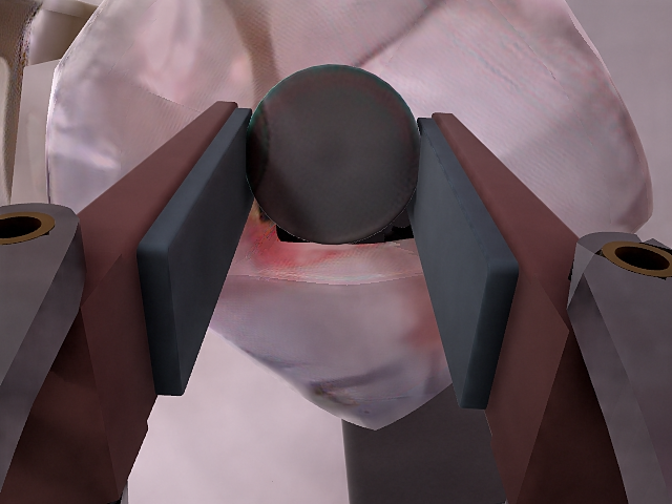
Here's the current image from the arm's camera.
closer: pixel [479, 76] or the dark grey disc at pixel [311, 126]:
the dark grey disc at pixel [311, 126]
pixel [426, 67] depth from viewpoint:
31.7 cm
farther from lens, pixel [580, 127] or pixel [402, 357]:
pixel [402, 357]
pixel [629, 271] depth:
4.2 cm
viewer distance to pixel [79, 442]:
4.7 cm
pixel [286, 44] depth value:
32.8 cm
